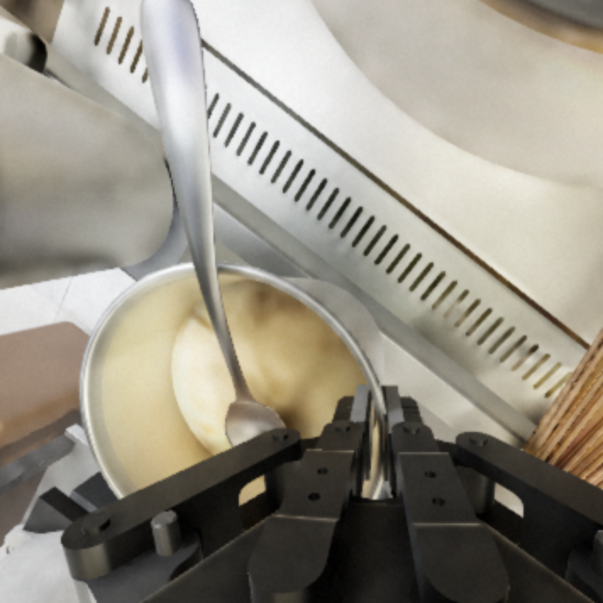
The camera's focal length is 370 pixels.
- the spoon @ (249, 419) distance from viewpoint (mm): 176
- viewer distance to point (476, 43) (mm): 193
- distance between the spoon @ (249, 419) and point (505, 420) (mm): 172
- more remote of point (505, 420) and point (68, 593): point (68, 593)
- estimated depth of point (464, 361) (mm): 281
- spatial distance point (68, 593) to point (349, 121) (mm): 394
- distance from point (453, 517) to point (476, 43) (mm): 219
